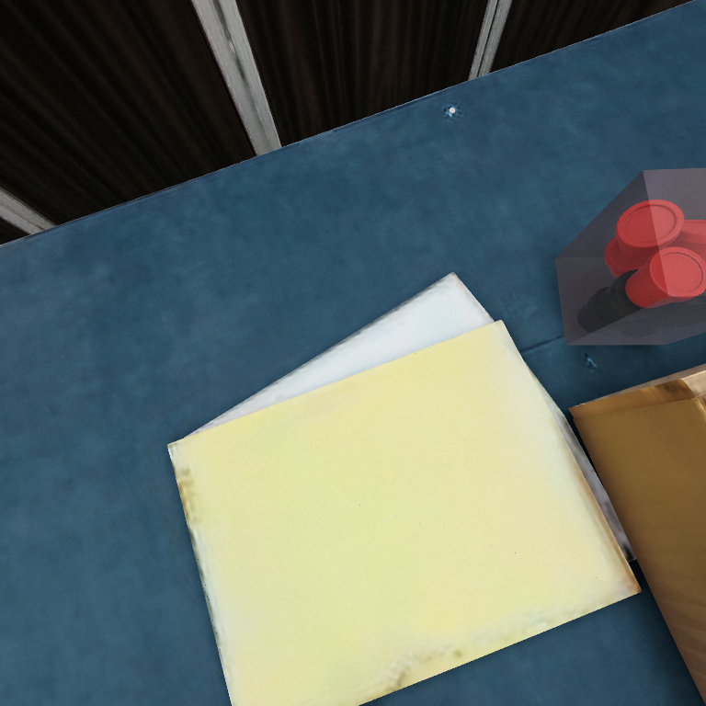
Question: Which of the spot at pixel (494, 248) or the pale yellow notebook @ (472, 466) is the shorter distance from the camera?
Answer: the pale yellow notebook @ (472, 466)

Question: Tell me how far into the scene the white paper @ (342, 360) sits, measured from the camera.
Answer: roughly 29.8 centimeters

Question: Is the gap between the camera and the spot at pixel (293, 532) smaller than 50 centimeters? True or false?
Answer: true

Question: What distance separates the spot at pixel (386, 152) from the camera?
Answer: roughly 34.7 centimeters

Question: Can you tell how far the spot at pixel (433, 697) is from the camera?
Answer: roughly 24.2 centimeters

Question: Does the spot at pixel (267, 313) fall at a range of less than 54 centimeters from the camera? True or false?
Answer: true

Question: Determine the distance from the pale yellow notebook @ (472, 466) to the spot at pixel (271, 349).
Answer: roughly 19.1 centimeters

